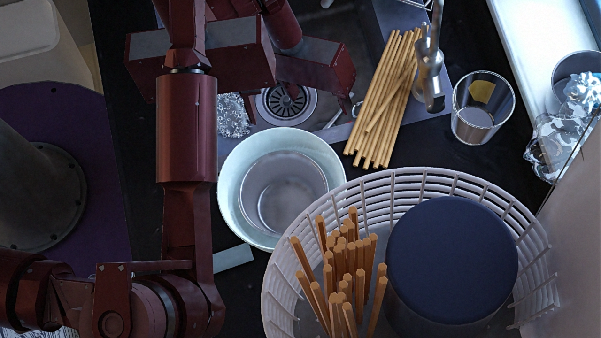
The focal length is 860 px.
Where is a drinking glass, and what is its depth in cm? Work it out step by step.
Pixel: (472, 111)
Edges: (454, 85), (501, 126)
Size in pixels = sqrt((501 - 454)^2 + (126 - 85)^2) = 62 px
Real size: about 8.6 cm
Depth = focal length * real size / size in pixels = 860 * 8.6 / 62 = 119.3 cm
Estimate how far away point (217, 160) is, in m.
0.84
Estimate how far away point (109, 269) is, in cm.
69.8
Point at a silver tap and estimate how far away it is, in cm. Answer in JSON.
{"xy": [428, 65], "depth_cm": 122.5}
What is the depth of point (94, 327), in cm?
69.8
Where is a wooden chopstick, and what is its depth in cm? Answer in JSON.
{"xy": [374, 140], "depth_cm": 129.2}
